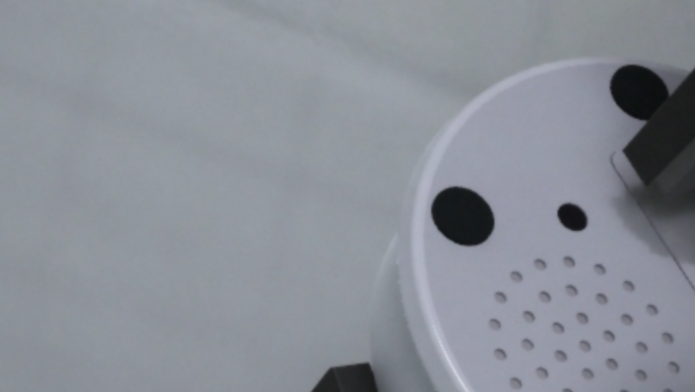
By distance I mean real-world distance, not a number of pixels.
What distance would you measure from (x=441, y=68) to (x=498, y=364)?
224 mm

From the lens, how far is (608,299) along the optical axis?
0.564 m

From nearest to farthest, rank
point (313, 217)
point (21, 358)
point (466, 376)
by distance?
point (466, 376) < point (21, 358) < point (313, 217)

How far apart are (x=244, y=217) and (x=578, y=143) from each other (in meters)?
0.160

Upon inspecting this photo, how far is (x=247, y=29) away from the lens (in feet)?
2.479

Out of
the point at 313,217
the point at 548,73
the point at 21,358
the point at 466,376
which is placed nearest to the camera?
the point at 466,376

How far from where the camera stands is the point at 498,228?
56.3 cm

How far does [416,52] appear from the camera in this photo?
30.26 inches

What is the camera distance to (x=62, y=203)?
0.713 metres

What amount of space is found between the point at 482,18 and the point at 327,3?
3.4cm

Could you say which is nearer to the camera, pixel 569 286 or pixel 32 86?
pixel 569 286

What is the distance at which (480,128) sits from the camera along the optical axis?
57.2 cm

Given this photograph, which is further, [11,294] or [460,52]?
[460,52]

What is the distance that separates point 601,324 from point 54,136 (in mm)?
188

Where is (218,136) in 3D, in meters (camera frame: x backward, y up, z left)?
(-0.737, 0.011, 0.025)

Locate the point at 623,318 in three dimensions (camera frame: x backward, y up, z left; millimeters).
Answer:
(-564, -18, -40)

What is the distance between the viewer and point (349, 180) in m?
0.742

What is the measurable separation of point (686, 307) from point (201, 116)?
7.46 inches

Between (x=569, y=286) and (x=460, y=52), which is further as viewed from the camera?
(x=460, y=52)

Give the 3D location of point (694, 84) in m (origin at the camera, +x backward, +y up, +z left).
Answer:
(-0.554, 0.016, -0.050)

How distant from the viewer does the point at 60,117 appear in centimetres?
72.5

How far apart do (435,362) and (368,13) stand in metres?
0.230

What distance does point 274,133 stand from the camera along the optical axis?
74.2cm
